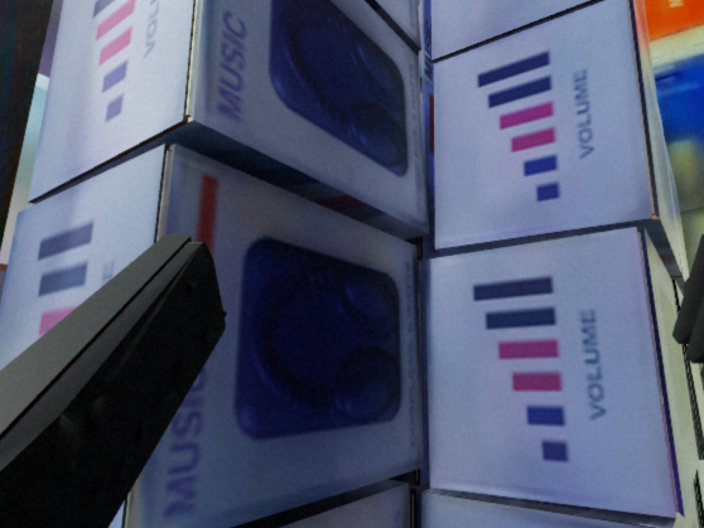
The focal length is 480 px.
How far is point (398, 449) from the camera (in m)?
0.186
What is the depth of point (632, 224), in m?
0.179
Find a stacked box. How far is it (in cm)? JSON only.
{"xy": [586, 377], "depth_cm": 17.3}
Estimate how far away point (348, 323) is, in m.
0.173
